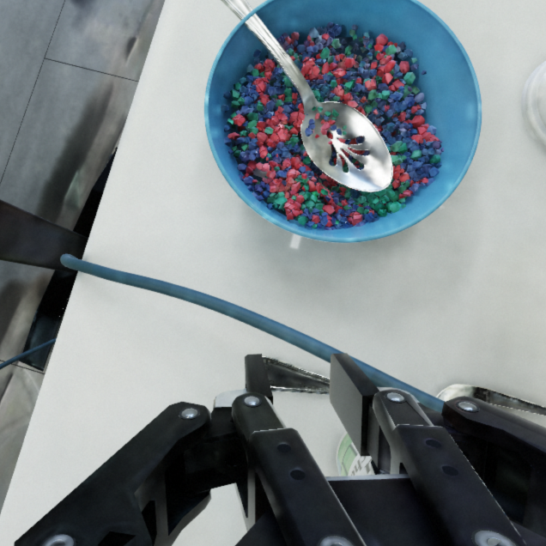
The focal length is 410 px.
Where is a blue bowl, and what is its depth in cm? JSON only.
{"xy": [442, 87], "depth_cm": 27.8}
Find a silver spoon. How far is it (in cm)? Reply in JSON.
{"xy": [373, 173], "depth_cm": 28.1}
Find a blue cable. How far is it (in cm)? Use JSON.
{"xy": [282, 334], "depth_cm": 22.7}
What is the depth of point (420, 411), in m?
0.112
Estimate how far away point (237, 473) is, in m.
0.115
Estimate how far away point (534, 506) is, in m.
0.098
